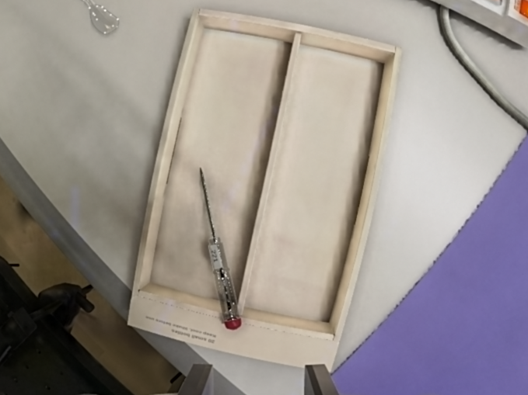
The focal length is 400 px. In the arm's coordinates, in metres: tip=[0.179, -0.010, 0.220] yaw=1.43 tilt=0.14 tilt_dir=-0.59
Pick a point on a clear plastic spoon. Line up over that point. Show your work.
Clear plastic spoon: pixel (110, 21)
Where the gripper would land: (275, 266)
Offset right in the picture ≈ -0.163 m
Offset up in the picture ≈ 0.235 m
Picture right, in the arm's axes = (cos(yaw), sin(yaw)) = (cos(1.43), sin(1.43)) = (0.140, 0.990)
Picture up, in the arm's axes = (-sin(yaw), cos(yaw)) = (-0.990, 0.140)
Move = offset right × picture right + offset up × picture up = -0.163 × (0.140, 0.990) + 0.235 × (-0.990, 0.140) = (-0.255, -0.128) m
Goal = tip + move = (0.179, -0.010) + (-0.255, -0.128) = (-0.076, -0.138) m
Distance to move = √((-0.255)² + (-0.128)²) = 0.285 m
Lined up already (within 0.02 m)? 0.285 ≥ 0.02, so no
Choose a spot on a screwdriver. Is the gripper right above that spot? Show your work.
Screwdriver: pixel (222, 274)
Where the gripper would land: (275, 266)
Offset right in the picture ≈ -0.043 m
Offset up in the picture ≈ 0.000 m
Picture right, in the arm's axes = (cos(yaw), sin(yaw)) = (cos(1.43), sin(1.43)) = (0.140, 0.990)
Picture up, in the arm's axes = (-sin(yaw), cos(yaw)) = (-0.990, 0.140)
Move = offset right × picture right + offset up × picture up = -0.043 × (0.140, 0.990) + 0.000 × (-0.990, 0.140) = (-0.006, -0.043) m
Goal = tip + move = (0.179, -0.010) + (-0.006, -0.043) = (0.173, -0.053) m
Distance to move = √((-0.006)² + (-0.043)²) = 0.043 m
Lined up (within 0.02 m)? 0.043 ≥ 0.02, so no
